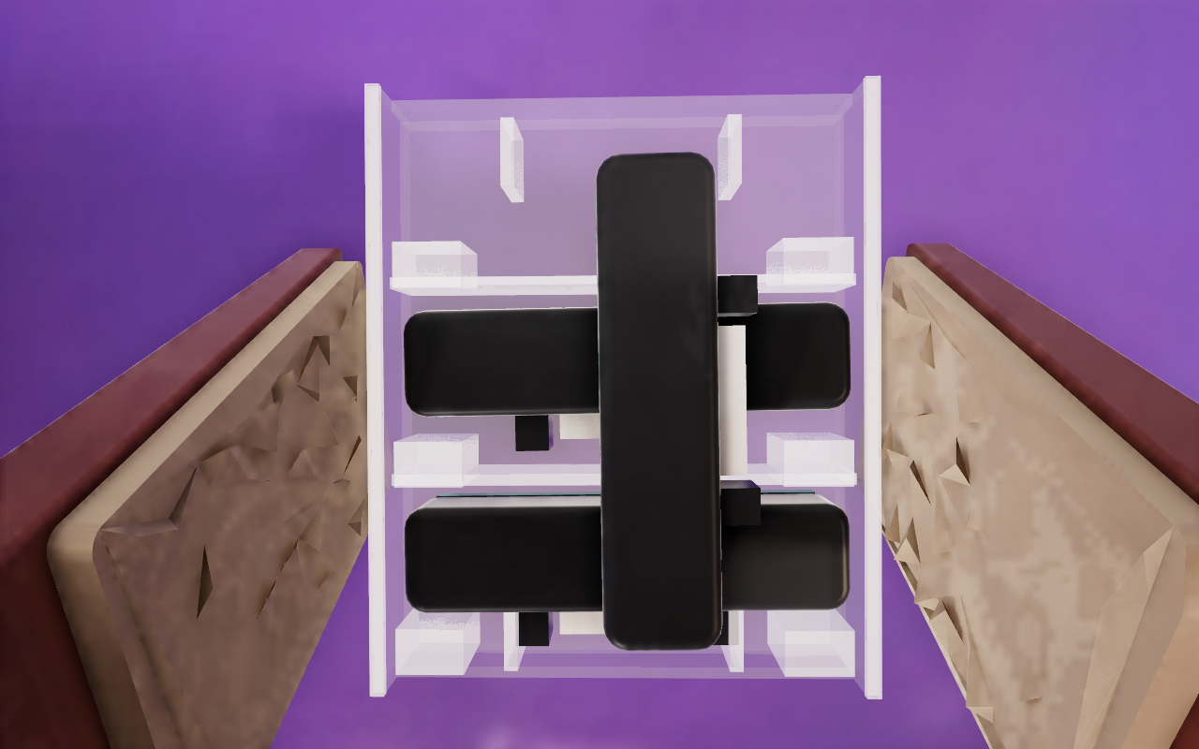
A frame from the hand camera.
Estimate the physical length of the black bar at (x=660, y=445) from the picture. 3.9 centimetres
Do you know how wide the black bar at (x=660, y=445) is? 1.2 centimetres
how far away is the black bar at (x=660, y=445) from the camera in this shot 6.1 centimetres
